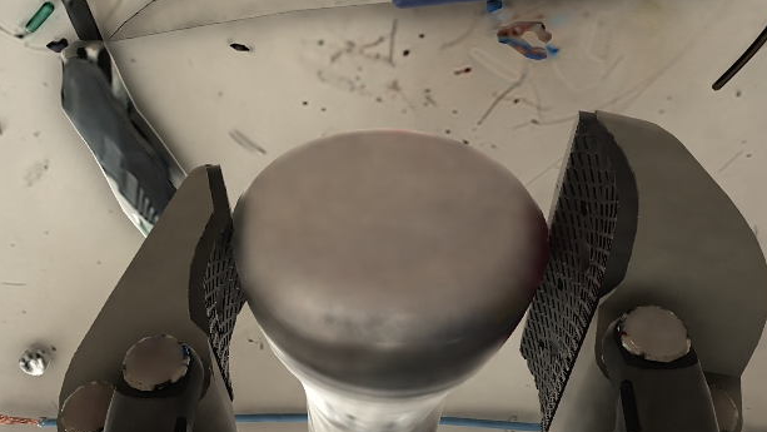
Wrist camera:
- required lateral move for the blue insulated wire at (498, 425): right
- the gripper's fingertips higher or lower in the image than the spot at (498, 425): higher
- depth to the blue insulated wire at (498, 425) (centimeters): 30.8
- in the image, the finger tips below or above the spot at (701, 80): below
